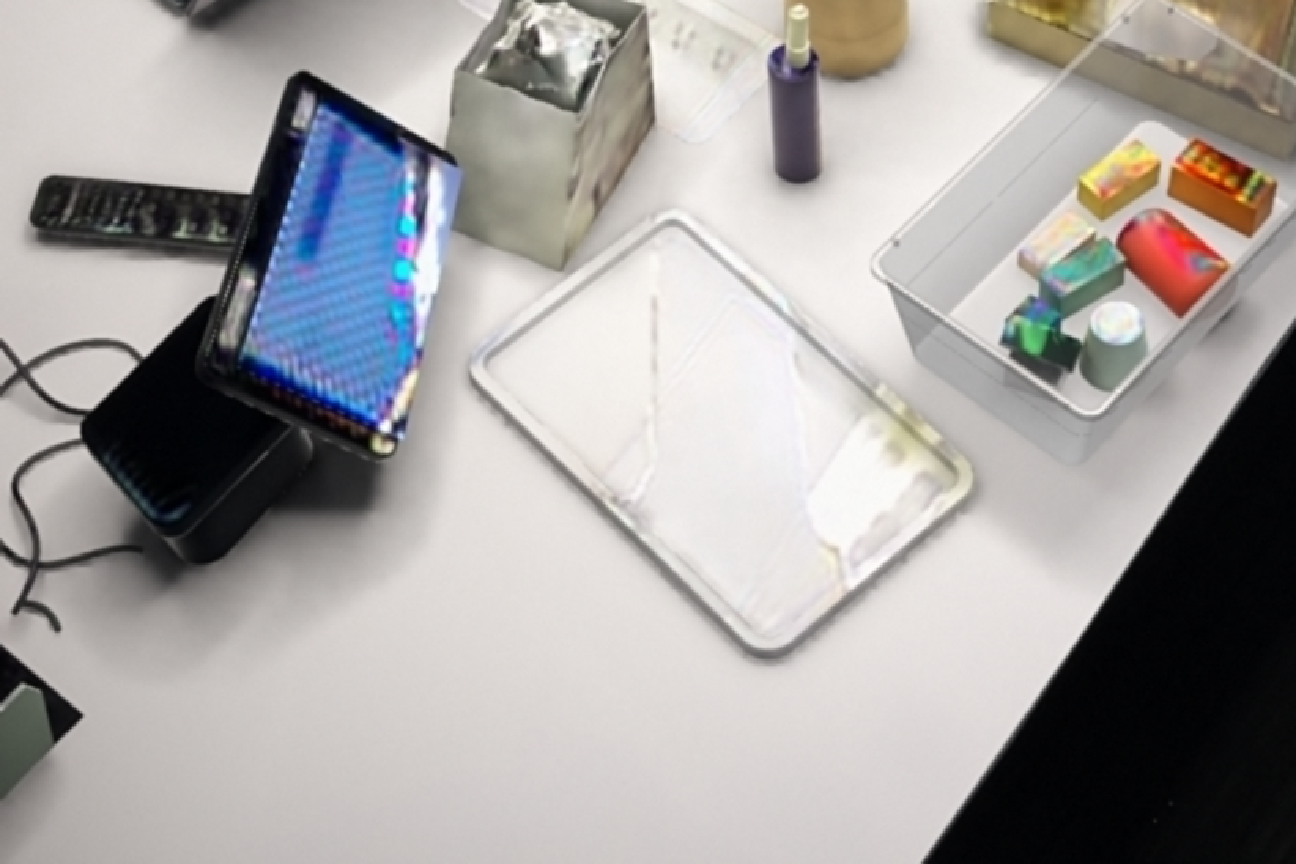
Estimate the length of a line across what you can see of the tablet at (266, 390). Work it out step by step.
Real span: about 34.7 cm
Edge pixels: (172, 547), (420, 135)
Span in pixels = sqrt((420 - 172)^2 + (547 - 135)^2) = 481 px
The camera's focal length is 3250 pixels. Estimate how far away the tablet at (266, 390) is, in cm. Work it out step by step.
Distance = focal length * real span / span in pixels = 3250 * 34.7 / 481 = 234.5 cm
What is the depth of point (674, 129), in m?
2.460
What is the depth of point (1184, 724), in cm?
300.0
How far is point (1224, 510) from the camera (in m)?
3.140
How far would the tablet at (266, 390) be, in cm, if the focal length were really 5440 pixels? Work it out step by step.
Distance = focal length * real span / span in pixels = 5440 * 34.7 / 481 = 392.4 cm
